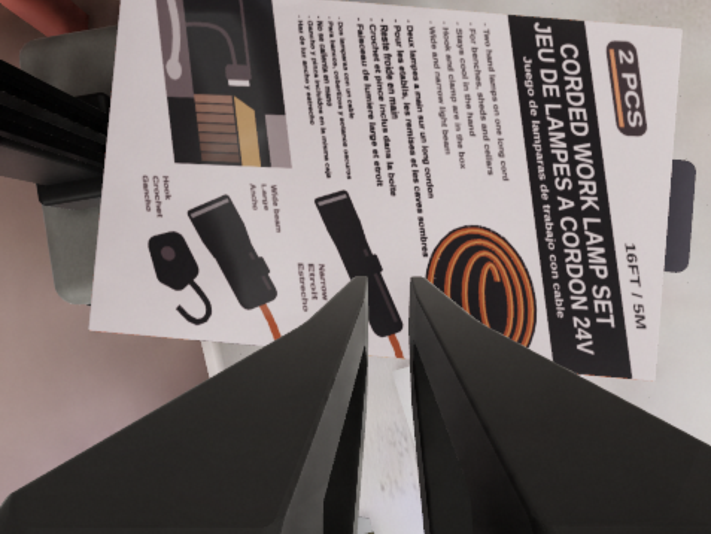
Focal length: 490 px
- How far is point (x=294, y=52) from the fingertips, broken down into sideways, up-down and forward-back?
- left 27 mm; up 42 mm; forward 65 mm
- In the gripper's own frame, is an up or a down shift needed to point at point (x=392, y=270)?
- down
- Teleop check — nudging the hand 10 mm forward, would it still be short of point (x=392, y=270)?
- yep
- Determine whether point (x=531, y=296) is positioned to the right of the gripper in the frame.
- yep
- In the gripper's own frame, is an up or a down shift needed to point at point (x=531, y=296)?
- down
